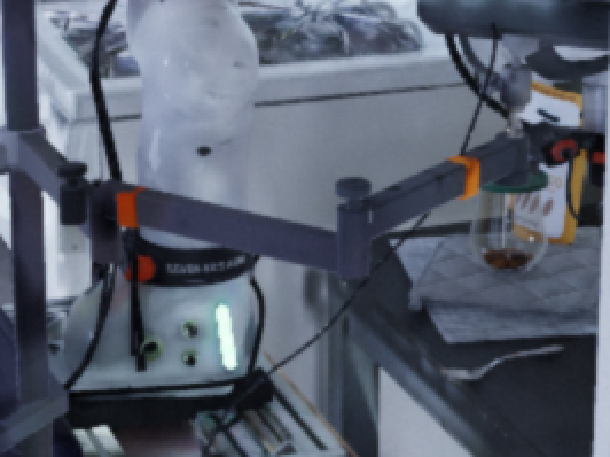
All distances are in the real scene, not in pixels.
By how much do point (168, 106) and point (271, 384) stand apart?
12.62 inches

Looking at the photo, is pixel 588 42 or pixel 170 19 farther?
pixel 170 19

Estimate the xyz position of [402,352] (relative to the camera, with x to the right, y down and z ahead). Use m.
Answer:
(0.111, 0.140, 2.747)

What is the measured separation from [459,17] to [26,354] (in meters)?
0.514

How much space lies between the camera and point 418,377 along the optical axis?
271.0cm

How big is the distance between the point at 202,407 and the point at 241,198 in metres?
0.212

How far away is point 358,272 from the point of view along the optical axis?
179.8 cm

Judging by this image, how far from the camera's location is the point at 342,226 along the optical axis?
1.788 meters

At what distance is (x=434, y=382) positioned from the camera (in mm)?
2666

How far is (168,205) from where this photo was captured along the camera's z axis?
1.864 metres

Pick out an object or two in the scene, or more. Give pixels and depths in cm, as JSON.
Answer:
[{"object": "clear glass container", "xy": [514, 246], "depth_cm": 276.9}, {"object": "grey woven placemat", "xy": [455, 315], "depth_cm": 271.7}]

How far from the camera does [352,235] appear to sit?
178.7 centimetres

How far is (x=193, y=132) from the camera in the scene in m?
2.316

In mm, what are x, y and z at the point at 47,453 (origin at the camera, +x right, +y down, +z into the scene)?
(-234, 204, 2201)

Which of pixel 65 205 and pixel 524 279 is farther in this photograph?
pixel 524 279

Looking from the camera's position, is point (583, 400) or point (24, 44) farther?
point (583, 400)

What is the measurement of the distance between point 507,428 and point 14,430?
0.565 metres

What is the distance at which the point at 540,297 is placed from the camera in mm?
2742
